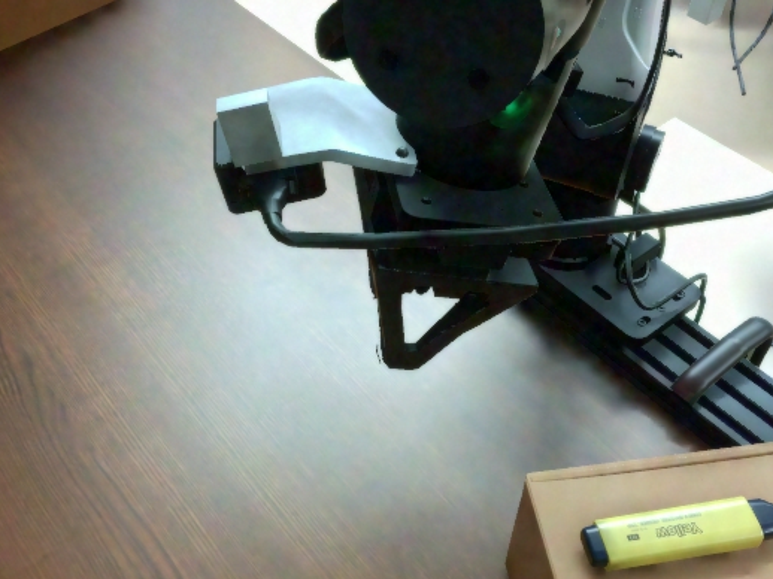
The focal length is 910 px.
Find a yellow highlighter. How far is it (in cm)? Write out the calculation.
Location: (639, 530)
Edges: (687, 506), (696, 556)
Size in pixels = sqrt((696 - 687)^2 + (556 - 506)^2) = 51 px
True size: about 2.4 cm
Depth = focal length * true size / size in pixels = 910 * 2.4 / 51 = 42.8 cm
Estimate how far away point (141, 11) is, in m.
0.94
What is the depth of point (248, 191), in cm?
34.7
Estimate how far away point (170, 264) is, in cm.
71.6
